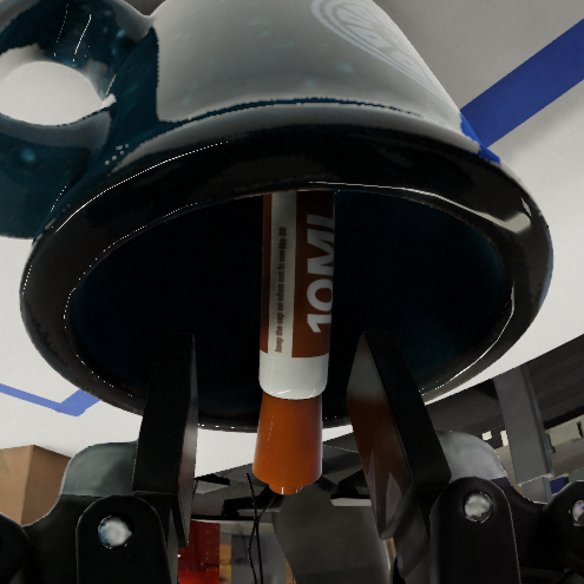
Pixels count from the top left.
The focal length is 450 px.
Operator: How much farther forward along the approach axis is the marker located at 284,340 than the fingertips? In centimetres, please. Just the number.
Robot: 0.7
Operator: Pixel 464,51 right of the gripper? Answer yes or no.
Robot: yes
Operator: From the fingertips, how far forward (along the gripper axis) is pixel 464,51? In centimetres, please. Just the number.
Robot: 7.1
